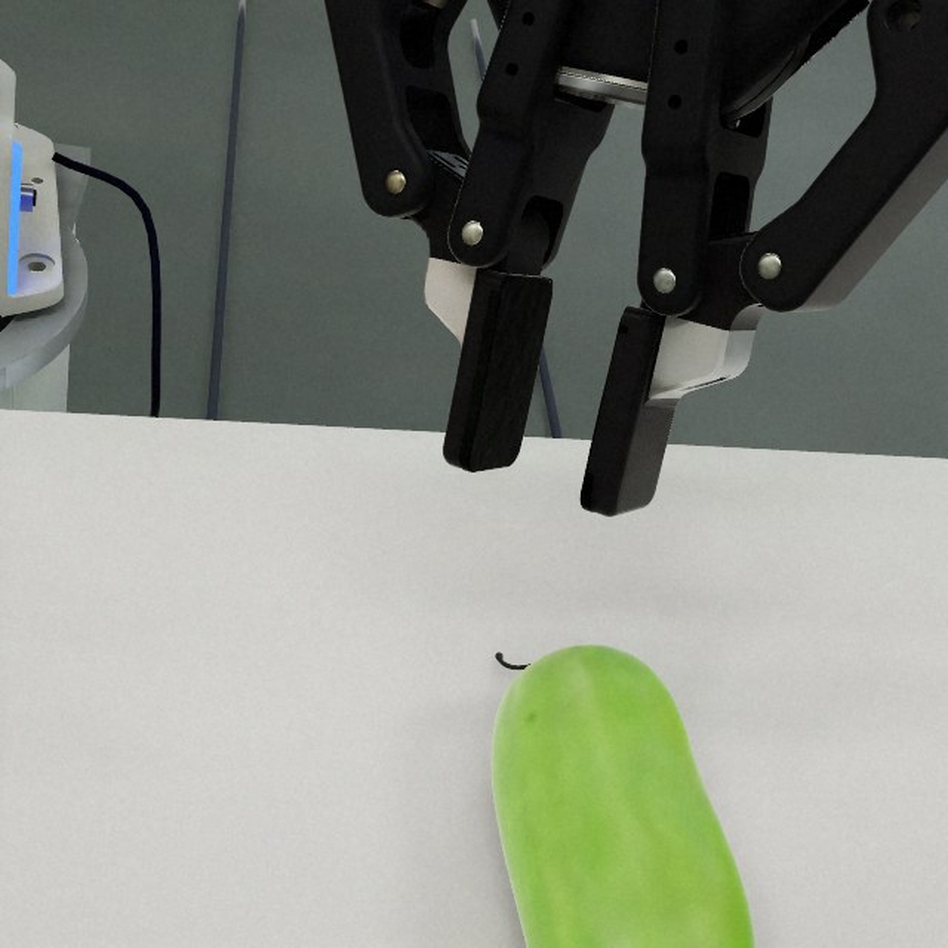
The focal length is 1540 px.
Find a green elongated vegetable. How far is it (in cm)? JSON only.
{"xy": [618, 732], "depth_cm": 36.9}
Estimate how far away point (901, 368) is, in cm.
211.6
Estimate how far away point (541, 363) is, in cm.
192.1
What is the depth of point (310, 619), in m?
0.443
